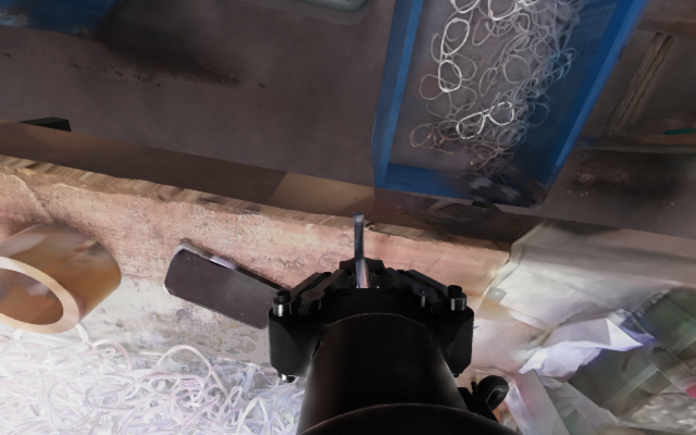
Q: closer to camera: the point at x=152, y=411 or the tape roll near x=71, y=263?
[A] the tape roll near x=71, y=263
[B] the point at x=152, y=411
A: A
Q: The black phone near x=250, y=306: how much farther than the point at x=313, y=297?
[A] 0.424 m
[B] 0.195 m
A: B
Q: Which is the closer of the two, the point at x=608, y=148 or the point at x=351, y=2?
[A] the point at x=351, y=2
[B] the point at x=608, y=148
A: A
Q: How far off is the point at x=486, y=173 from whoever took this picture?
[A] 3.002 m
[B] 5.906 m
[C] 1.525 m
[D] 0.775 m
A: D
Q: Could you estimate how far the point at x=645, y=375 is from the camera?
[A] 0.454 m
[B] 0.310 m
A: B
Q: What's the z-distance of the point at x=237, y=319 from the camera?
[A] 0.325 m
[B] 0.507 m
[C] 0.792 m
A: A
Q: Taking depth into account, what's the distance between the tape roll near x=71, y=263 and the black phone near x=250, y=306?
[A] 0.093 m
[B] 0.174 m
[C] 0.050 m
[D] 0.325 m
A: B
